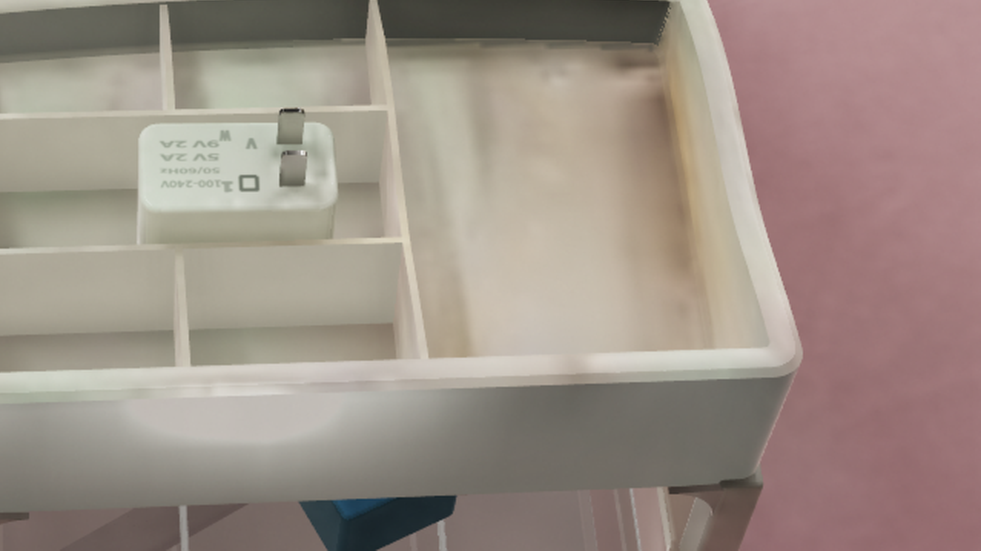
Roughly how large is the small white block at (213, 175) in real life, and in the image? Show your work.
True span ≈ 4.9 cm
Endpoints: (138, 178), (336, 172)
Apparent span = sqrt((336 - 138)^2 + (178 - 172)^2) = 198 px
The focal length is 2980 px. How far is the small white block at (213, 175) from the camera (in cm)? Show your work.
Distance from the camera = focal length * true span / apparent span = 2980 * 4.9 / 198 = 73.7 cm
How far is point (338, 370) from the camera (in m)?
0.704
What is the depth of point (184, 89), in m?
0.814
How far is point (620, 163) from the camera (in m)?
0.811
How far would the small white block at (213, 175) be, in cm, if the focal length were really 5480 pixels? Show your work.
Distance from the camera = focal length * true span / apparent span = 5480 * 4.9 / 198 = 135.6 cm
